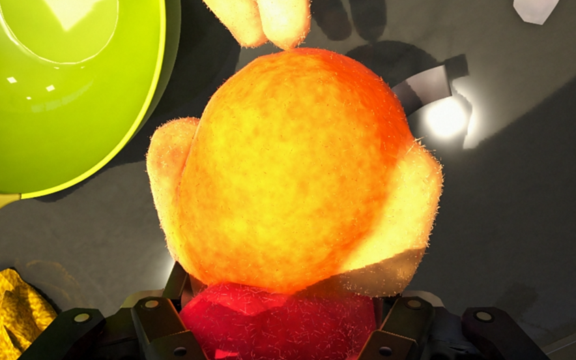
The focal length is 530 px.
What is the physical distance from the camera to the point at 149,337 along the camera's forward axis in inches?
5.40

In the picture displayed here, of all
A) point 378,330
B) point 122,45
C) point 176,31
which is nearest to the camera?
point 378,330

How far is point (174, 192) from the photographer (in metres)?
0.172

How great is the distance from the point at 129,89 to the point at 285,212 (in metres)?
0.200

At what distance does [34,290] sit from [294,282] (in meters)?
0.300

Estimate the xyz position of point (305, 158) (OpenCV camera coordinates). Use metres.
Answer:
(0.005, -0.006, 0.137)

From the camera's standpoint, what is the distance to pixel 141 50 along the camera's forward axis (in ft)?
1.003

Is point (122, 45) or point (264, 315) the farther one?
point (122, 45)

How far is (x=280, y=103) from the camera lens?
5.53 inches

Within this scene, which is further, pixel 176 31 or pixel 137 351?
pixel 176 31

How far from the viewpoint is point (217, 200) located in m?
0.150

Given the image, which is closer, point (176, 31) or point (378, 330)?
point (378, 330)

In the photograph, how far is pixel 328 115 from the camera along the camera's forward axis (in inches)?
5.48

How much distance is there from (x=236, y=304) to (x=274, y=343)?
0.59 inches

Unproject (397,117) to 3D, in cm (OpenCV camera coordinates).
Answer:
(3.1, -1.8, 15.1)

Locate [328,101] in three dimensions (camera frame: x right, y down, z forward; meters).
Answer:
(0.011, -0.021, 0.140)

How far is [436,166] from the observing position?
5.87 inches

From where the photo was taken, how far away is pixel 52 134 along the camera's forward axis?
313 millimetres

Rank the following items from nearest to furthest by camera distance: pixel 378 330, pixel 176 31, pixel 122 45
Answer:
pixel 378 330, pixel 176 31, pixel 122 45

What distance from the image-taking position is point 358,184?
0.140 meters

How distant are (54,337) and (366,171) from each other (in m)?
0.093

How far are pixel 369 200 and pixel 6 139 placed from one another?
25.1cm
